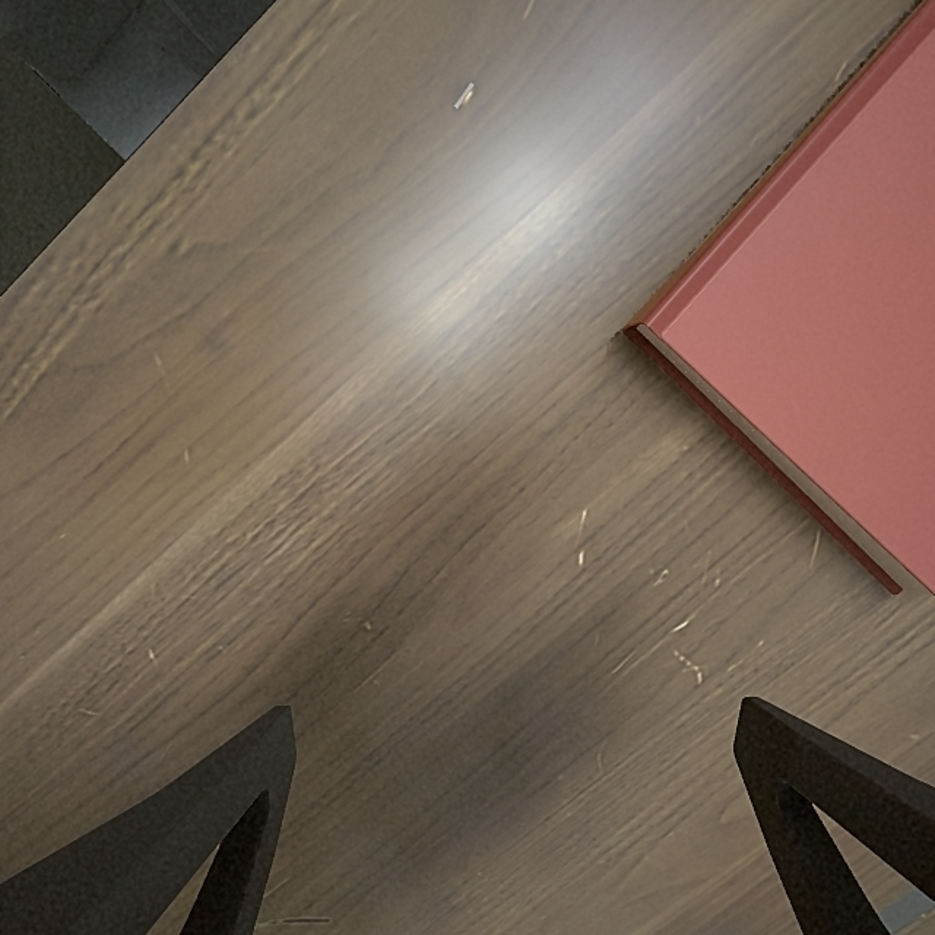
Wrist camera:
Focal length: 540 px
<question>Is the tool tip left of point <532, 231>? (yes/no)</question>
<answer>Yes.</answer>
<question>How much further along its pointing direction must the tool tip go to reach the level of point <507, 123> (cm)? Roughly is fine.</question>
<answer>13 centimeters.</answer>
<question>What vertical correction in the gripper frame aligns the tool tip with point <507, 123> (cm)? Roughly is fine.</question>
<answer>Up 14 centimeters.</answer>
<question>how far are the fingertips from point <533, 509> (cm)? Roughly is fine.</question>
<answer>12 centimeters.</answer>
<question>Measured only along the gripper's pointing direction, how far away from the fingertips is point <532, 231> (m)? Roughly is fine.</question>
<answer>0.13 meters.</answer>
